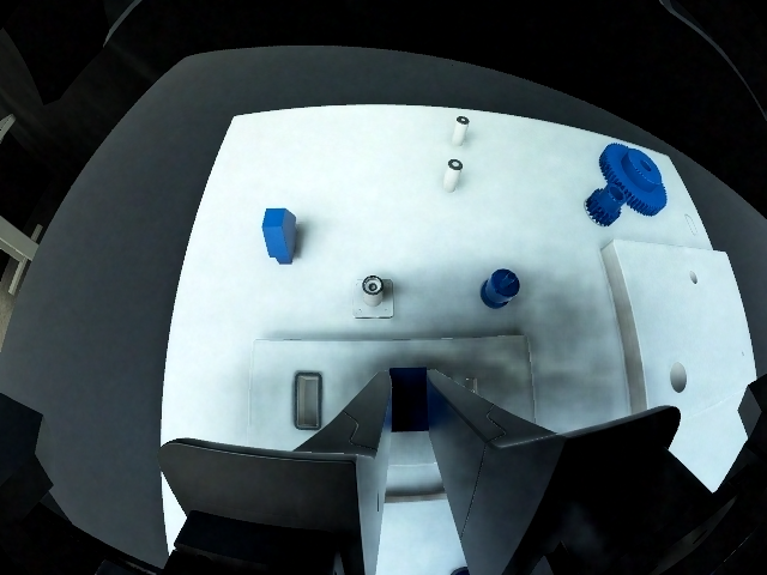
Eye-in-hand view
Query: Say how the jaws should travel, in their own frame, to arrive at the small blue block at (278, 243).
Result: 5.0 centimeters left, then 4.6 centimeters up, then 3.6 centimeters forward
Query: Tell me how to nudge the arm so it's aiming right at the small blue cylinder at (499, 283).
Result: 4.4 centimeters right, then 2.9 centimeters up
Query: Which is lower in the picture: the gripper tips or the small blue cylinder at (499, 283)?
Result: the gripper tips
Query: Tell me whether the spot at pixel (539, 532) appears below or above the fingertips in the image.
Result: below
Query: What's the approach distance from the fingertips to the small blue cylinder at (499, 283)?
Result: 3.0 centimeters
